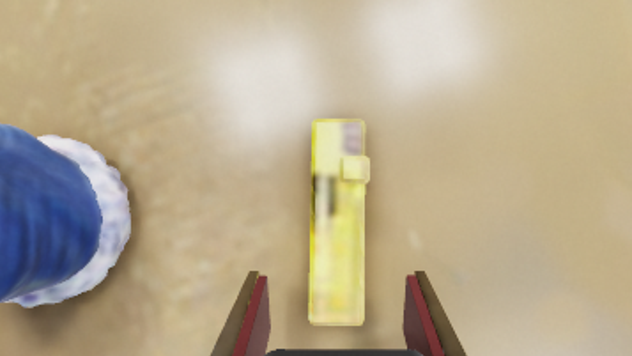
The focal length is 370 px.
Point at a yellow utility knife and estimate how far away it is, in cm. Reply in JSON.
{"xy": [344, 199], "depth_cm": 16.7}
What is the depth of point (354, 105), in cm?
17.9
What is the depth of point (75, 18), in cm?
18.2
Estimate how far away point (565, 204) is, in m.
0.18
